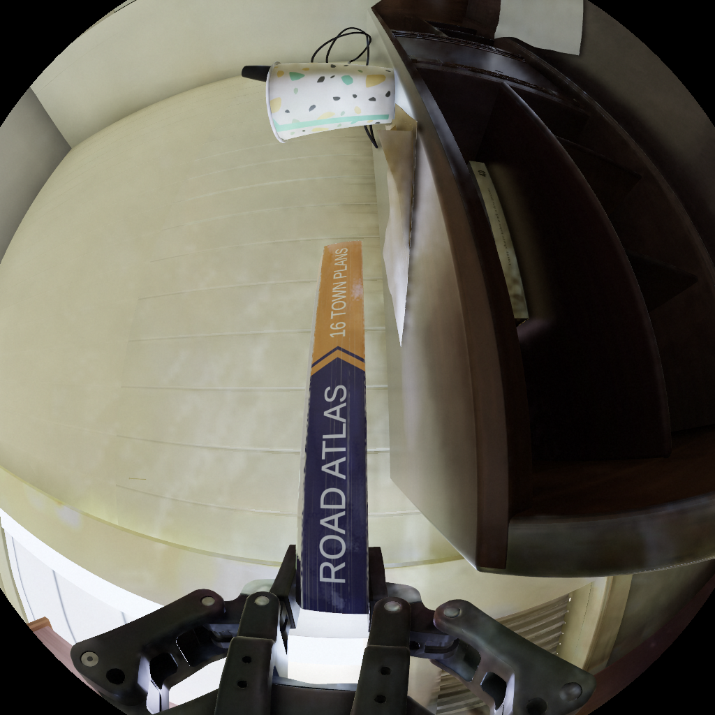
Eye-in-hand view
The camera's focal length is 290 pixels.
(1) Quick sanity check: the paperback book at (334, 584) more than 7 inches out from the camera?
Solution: No
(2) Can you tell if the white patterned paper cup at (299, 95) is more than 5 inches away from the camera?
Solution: Yes
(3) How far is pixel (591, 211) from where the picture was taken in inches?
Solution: About 5.2 inches
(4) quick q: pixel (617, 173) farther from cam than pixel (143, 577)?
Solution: No
